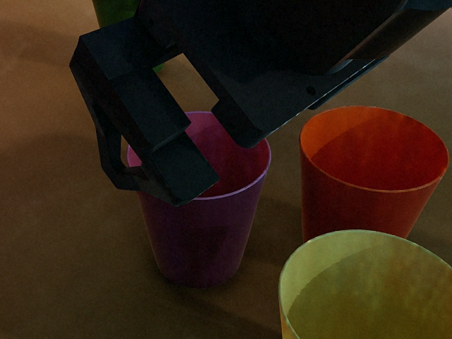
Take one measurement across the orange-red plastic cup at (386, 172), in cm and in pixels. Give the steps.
True span ≈ 7.3 cm
Edges: (300, 175), (446, 170)
Span in pixels = sqrt((446 - 300)^2 + (175 - 170)^2) = 146 px
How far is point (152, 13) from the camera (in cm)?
18.5
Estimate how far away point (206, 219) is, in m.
0.27
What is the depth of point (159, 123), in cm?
18.9
